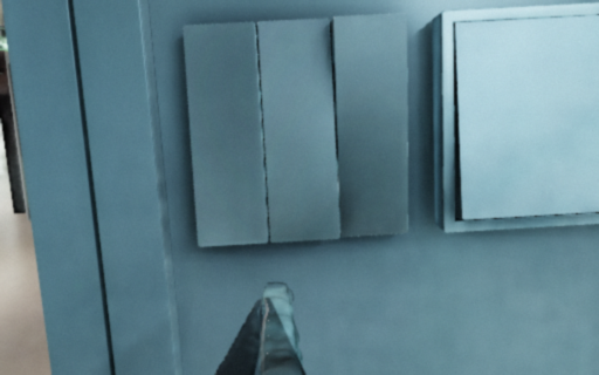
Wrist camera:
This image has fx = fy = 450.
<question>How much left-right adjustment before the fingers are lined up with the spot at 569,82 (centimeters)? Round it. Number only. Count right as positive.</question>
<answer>11</answer>
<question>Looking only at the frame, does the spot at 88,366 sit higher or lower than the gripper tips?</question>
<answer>Lower</answer>
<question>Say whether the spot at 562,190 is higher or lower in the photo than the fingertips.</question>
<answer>Higher</answer>
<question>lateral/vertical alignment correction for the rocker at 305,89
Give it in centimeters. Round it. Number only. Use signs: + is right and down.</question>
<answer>(1, -3)</answer>
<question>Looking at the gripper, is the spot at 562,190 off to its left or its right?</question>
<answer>right</answer>
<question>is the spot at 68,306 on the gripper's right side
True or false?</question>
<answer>False</answer>
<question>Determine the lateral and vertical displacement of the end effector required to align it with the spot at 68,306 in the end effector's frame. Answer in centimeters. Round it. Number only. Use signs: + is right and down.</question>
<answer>(-8, 5)</answer>
